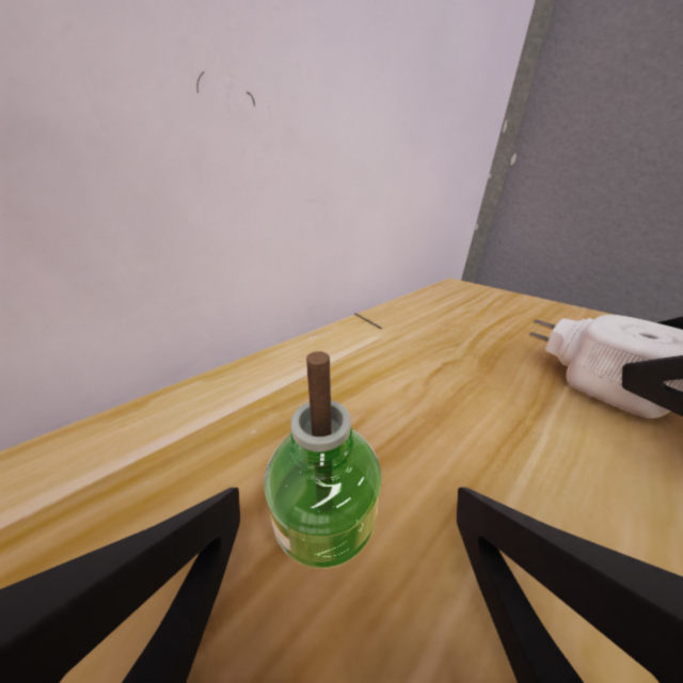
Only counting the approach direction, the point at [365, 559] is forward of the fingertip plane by 0.7 centimeters.
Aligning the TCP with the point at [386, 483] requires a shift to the right.
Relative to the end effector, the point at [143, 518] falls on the left.
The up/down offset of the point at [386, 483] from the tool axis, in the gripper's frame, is 1.7 centimeters down.
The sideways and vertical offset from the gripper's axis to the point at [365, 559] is 0.7 centimeters to the right and 2.9 centimeters down.
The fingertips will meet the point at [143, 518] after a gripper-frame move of 9.0 centimeters to the left, 2.3 centimeters down and 2.1 centimeters forward.
